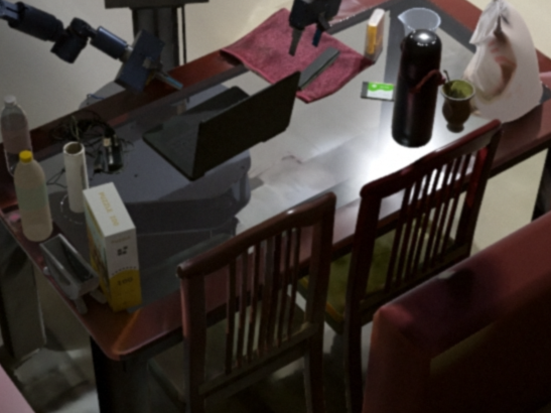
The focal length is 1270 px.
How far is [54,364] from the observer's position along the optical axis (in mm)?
3939

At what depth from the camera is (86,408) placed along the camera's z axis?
3.822 meters

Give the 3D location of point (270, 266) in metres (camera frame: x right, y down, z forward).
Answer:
(-0.012, 0.142, 3.009)

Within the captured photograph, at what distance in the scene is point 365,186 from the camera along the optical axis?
3049 millimetres

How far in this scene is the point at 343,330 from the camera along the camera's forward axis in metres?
3.468

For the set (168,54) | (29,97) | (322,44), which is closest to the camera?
(322,44)

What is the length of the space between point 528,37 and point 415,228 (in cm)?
67.1

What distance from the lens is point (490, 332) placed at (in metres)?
2.878

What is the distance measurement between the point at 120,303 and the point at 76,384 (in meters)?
0.920

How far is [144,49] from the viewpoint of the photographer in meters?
3.449

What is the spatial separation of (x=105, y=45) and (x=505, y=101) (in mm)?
1097

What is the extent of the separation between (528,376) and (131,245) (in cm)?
104.4

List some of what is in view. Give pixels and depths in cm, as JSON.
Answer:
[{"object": "black laptop", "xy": [187, 131], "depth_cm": 349.5}, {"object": "black power adapter", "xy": [115, 157], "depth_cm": 341.4}, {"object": "white plastic bag", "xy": [512, 73], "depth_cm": 347.2}, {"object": "black thermos flask", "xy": [416, 112], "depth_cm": 340.7}, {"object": "chair", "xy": [264, 339], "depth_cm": 321.6}, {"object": "puzzle box", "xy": [105, 225], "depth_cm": 290.2}]

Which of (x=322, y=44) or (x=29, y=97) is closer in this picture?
(x=322, y=44)

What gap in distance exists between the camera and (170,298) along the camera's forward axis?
310.0 cm

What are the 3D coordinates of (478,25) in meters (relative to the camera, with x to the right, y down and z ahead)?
(0.567, -0.504, 3.553)

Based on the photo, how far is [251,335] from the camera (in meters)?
3.162

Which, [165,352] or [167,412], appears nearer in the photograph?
[165,352]
